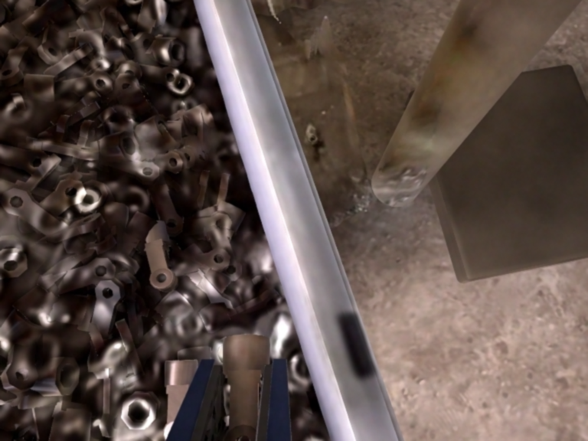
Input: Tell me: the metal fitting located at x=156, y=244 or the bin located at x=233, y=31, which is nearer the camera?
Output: the bin
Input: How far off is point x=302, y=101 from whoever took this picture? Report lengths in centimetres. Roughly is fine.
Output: Roughly 91 cm.
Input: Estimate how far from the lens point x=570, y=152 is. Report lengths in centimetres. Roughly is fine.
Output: The depth is 83 cm.
